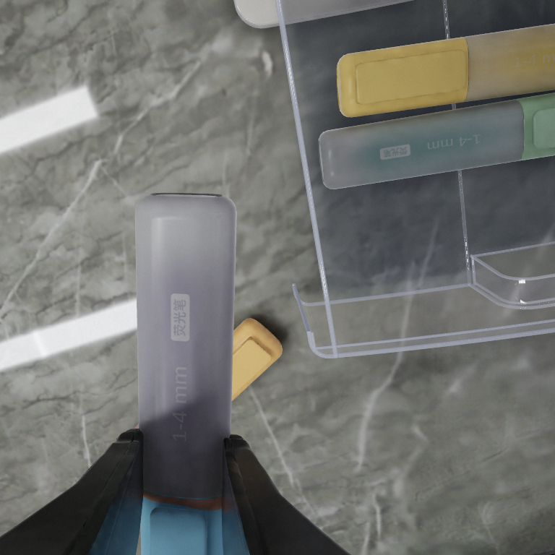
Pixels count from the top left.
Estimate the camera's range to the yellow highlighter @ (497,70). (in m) The depth of the yellow highlighter @ (497,70) is 0.200 m.
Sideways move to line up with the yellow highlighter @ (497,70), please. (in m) The left/right gap between the gripper fingers and the yellow highlighter @ (497,70) measures 0.109 m to the right.
